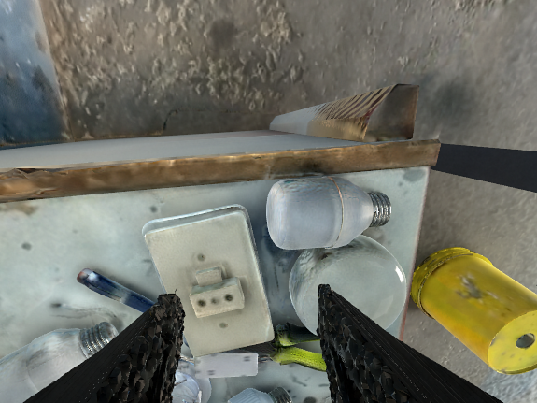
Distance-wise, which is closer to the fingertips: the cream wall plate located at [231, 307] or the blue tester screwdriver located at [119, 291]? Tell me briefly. closer: the cream wall plate
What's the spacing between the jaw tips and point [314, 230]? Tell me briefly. approx 3 inches
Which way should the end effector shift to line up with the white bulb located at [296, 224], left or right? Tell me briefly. My answer: right.
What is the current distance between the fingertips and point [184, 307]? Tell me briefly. I estimate 5 inches.
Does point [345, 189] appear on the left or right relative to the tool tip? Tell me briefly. I'm going with right.
